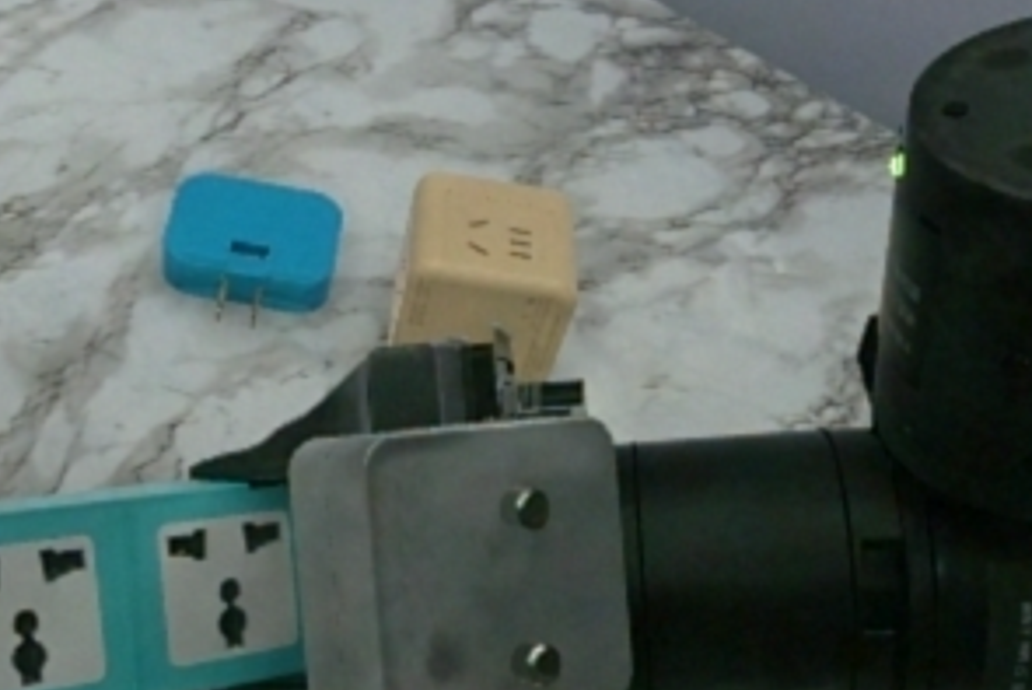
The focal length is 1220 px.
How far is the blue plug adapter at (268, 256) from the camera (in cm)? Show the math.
Physical size ≈ 6.5 cm
Opposite edges: (161, 237), (335, 268)
Size in the image = √((335 − 161)² + (268 − 237)²) = 177 px
Depth = focal length × physical size / size in the image = 1220 × 6.5 / 177 = 44.8 cm
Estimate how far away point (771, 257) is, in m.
0.524
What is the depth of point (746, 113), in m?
0.596
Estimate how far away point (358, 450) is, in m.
0.157
